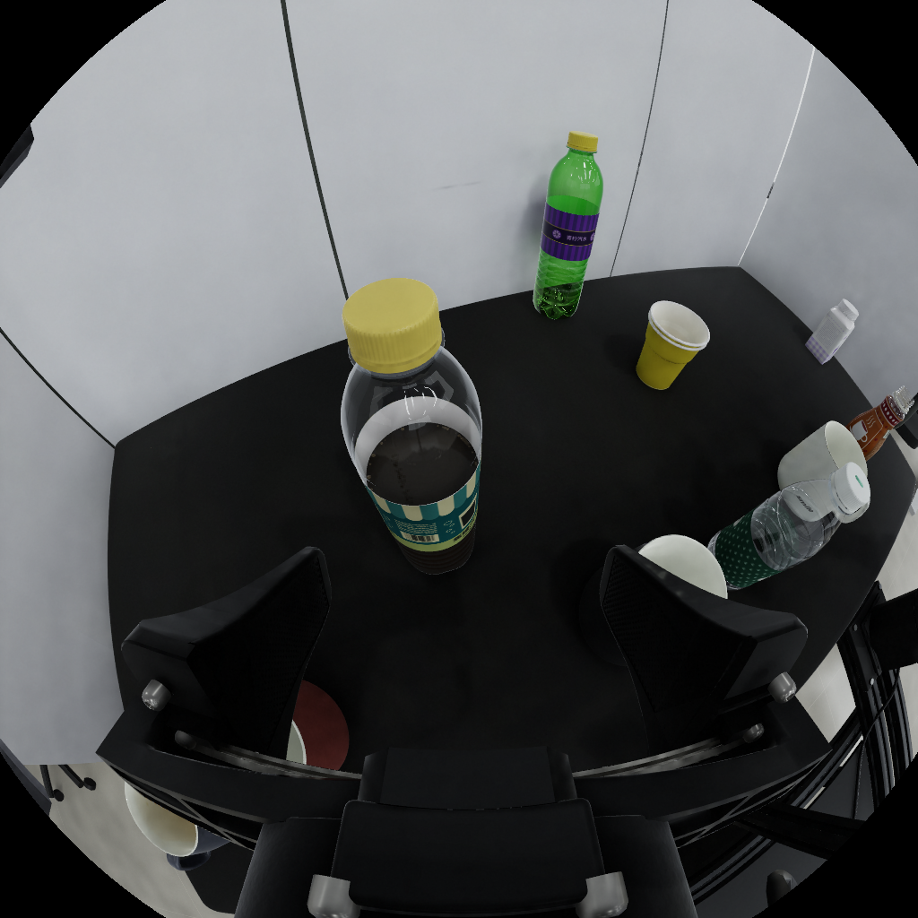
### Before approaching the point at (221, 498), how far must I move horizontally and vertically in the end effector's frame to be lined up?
25.3 centimetres to the left / 6.9 centimetres down

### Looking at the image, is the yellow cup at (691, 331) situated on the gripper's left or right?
Right

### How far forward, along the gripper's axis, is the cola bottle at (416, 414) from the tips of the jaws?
2.1 centimetres

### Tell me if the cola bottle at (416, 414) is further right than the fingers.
No

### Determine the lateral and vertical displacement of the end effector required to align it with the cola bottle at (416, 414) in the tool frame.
1.7 centimetres to the left / 4.9 centimetres up

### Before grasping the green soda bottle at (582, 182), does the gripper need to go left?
No

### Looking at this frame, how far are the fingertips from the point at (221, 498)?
33.3 centimetres

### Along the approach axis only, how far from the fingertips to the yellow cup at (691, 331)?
28.5 centimetres

